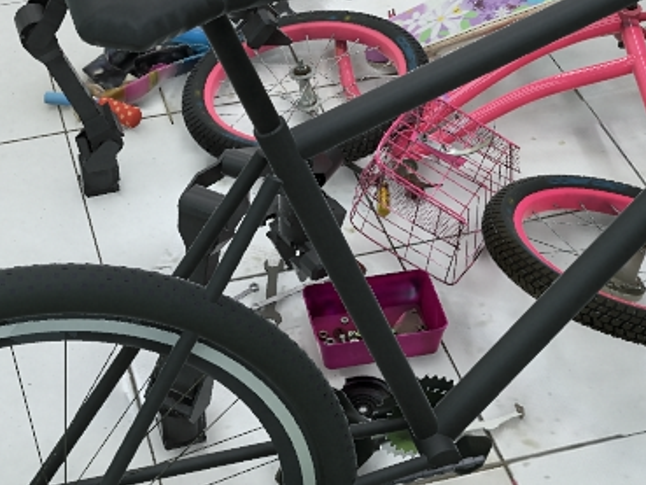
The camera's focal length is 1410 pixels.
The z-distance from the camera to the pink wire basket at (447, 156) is 2.36 m.
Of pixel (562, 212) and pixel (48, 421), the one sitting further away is pixel (562, 212).
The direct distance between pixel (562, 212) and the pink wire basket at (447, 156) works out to 0.27 m.
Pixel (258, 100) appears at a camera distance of 1.33 m.
